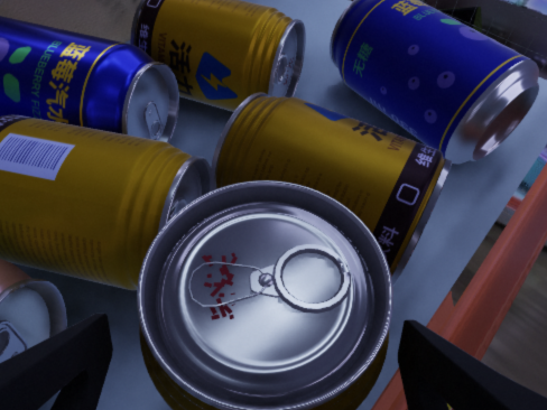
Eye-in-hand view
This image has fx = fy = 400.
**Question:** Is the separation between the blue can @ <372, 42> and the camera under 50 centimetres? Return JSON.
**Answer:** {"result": true}

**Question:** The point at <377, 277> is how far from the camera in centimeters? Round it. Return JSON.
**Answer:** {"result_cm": 10}

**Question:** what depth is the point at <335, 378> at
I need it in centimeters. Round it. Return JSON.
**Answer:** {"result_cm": 9}

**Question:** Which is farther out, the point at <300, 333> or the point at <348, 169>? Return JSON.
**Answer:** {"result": "point at <348, 169>"}

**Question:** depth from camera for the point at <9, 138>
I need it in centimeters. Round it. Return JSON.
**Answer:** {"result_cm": 16}

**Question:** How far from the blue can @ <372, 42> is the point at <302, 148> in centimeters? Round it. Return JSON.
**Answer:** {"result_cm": 11}

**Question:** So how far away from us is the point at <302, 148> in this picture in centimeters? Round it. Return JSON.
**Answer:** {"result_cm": 16}

